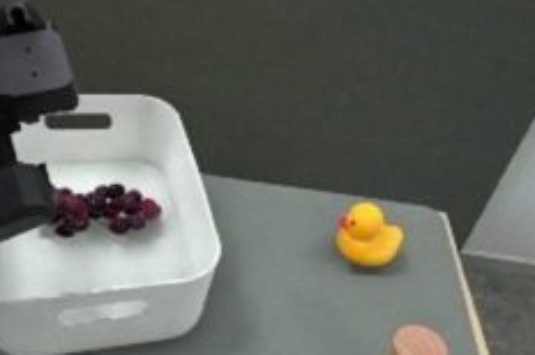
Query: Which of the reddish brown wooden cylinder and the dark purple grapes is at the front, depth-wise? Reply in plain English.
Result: The reddish brown wooden cylinder sits closer.
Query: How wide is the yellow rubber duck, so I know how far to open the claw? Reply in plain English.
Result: Around 7.3 cm across.
